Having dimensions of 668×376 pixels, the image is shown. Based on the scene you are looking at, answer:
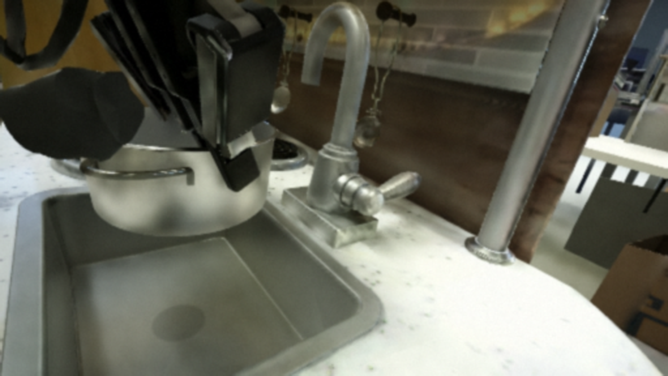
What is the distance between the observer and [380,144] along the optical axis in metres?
0.43

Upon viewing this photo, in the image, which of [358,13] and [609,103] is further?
[609,103]

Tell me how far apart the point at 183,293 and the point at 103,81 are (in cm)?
26.8

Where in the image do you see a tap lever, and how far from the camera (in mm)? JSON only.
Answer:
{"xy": [362, 199], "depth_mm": 264}

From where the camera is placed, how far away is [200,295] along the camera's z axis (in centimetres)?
28.8

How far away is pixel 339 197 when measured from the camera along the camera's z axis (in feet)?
0.92

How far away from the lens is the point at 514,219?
28.9 cm

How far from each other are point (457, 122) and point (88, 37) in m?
0.58

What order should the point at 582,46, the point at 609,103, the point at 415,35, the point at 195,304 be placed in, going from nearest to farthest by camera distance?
the point at 582,46
the point at 195,304
the point at 415,35
the point at 609,103

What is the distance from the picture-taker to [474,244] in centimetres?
31.0

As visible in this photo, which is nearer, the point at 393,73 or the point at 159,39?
the point at 159,39

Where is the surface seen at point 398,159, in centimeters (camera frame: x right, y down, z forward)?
(8.2, -3.6, 41.2)

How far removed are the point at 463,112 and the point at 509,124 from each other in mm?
48

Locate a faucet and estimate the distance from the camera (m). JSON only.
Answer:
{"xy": [358, 24], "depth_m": 0.259}

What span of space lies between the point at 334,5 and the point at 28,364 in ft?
0.99

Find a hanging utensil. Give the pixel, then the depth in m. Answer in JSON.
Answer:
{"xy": [362, 133], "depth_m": 0.382}

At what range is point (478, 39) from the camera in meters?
0.30

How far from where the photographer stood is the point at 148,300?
27.2 cm

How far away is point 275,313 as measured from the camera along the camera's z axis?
283 millimetres

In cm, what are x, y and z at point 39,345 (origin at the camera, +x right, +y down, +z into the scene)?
(-13.5, 7.2, 15.0)
